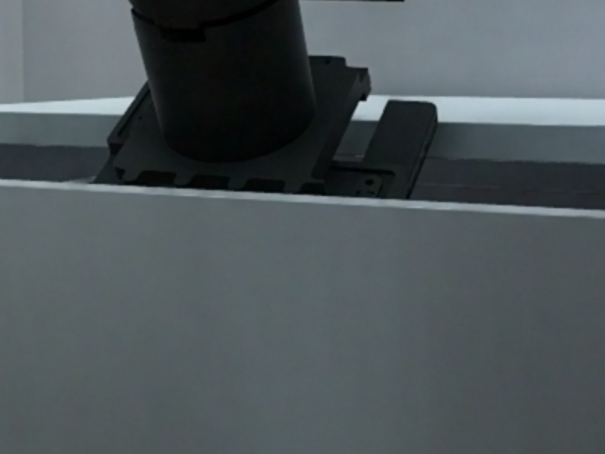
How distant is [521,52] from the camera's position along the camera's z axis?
849mm

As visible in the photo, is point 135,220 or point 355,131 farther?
point 355,131

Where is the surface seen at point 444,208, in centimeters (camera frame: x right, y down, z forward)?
(4.0, -0.5, 35.2)

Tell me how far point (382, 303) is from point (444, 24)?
53.3cm

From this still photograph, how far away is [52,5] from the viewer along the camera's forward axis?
3.151 feet

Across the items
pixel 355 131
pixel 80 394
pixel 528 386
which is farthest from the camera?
pixel 355 131

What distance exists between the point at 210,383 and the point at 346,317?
0.163ft

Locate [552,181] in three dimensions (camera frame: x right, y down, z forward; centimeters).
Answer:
(16.4, -3.0, 81.6)

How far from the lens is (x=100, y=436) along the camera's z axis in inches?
15.71

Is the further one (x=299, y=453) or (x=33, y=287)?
(x=33, y=287)

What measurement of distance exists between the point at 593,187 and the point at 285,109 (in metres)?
0.427

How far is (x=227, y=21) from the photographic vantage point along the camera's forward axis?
0.400 metres

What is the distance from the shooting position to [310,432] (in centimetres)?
37.4

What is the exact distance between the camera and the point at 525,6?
0.844 metres

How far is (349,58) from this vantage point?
0.889 meters

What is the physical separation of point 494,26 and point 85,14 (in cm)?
31.4

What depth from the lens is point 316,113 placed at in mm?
448

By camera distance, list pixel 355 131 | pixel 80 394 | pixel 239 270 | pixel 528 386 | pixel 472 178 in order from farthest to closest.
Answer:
pixel 472 178 → pixel 355 131 → pixel 80 394 → pixel 239 270 → pixel 528 386

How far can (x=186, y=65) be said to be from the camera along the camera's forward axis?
1.342 feet

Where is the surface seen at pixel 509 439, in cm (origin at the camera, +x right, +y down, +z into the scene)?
(5.8, 6.0, 35.3)

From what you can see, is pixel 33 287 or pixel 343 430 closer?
pixel 343 430
